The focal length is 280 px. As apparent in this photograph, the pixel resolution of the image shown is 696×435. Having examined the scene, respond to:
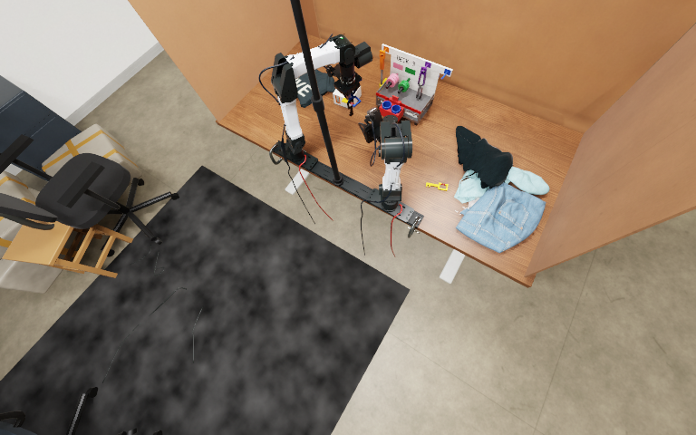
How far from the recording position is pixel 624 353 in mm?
1540

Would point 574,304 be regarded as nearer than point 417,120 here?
No

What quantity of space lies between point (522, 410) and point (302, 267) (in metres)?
1.464

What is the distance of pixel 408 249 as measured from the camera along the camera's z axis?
187.8cm

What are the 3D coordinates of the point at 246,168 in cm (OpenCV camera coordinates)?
(-81.5, -39.8, 226.1)

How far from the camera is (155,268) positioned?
1.978 meters

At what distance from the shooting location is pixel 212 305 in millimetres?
1838

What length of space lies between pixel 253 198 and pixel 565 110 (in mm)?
1933

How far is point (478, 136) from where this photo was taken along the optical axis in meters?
1.290

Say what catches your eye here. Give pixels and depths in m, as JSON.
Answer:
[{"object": "light blue denim shorts", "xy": [516, 218], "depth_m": 1.072}, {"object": "dark clothes", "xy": [491, 165], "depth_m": 1.150}]

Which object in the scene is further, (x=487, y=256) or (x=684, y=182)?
(x=487, y=256)

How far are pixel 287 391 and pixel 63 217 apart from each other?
1661 millimetres

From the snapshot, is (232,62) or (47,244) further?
(47,244)

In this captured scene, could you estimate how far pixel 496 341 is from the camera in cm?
161.9

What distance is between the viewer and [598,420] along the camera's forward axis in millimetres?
1436

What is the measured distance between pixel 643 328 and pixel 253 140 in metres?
2.380

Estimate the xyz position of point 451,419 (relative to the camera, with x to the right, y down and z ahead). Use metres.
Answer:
(0.553, 1.074, 1.493)

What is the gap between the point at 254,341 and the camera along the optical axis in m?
1.729
